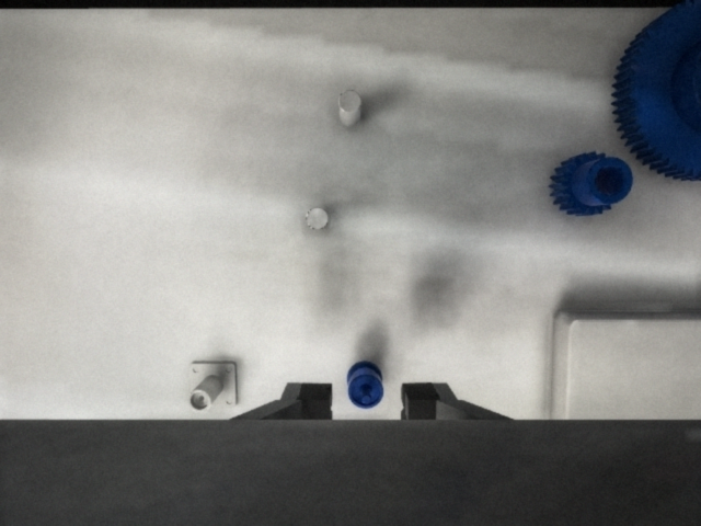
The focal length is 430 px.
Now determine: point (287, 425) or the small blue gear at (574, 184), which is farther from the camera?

The small blue gear at (574, 184)

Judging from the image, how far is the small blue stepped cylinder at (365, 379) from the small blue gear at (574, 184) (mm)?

100 mm

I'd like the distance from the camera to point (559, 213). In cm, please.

16.4 cm

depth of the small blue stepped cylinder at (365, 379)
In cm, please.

15.5 cm

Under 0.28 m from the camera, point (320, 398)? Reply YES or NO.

YES

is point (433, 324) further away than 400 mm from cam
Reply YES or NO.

NO

